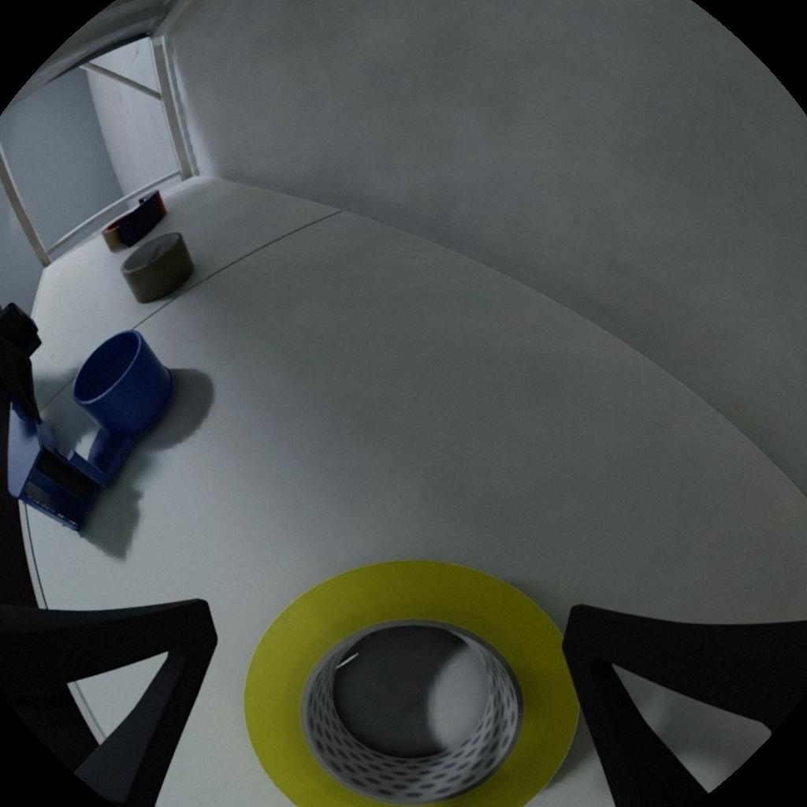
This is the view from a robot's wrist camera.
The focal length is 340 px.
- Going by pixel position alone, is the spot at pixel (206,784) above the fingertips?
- no
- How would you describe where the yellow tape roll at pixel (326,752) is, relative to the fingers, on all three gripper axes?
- left by 2.5 cm, down by 7.7 cm and forward by 1.1 cm
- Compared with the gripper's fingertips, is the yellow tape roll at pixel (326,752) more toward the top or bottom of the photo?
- bottom
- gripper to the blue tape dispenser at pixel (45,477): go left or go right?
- left
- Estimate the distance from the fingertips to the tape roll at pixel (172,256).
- 40.5 cm
